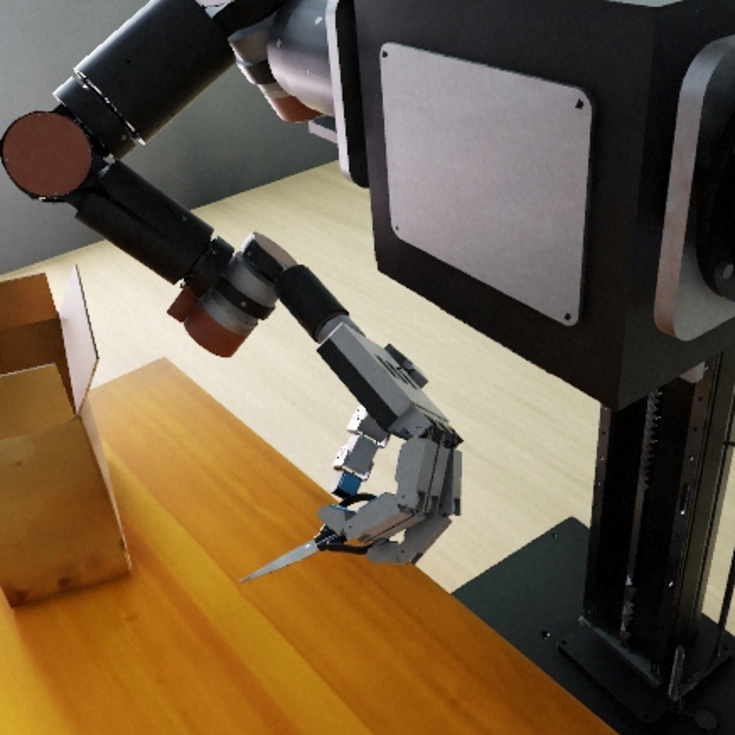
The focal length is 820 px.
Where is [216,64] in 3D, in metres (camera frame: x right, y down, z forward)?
(-0.166, -0.333, 0.889)

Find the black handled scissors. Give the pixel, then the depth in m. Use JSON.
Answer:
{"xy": [327, 543], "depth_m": 0.823}

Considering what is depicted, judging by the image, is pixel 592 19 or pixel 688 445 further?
pixel 688 445

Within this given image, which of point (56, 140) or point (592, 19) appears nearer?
point (592, 19)

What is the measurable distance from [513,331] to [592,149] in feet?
0.603

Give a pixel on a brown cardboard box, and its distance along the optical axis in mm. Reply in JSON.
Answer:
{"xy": [24, 376], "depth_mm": 764}

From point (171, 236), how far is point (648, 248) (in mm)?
500

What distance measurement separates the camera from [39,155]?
82.0cm

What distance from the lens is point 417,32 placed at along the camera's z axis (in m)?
0.620

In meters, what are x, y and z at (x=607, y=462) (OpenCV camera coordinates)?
(0.302, 0.119, 1.040)

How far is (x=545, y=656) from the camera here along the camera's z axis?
1.229m

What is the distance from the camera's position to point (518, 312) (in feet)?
2.131

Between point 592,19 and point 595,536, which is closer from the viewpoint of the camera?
point 592,19

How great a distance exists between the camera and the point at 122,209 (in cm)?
82.9

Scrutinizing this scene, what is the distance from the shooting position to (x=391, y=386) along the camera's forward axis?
746 millimetres

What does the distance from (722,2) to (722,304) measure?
187 millimetres

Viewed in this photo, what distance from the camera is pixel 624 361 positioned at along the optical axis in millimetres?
576

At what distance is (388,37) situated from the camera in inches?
25.68

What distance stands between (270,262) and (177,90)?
0.213 meters
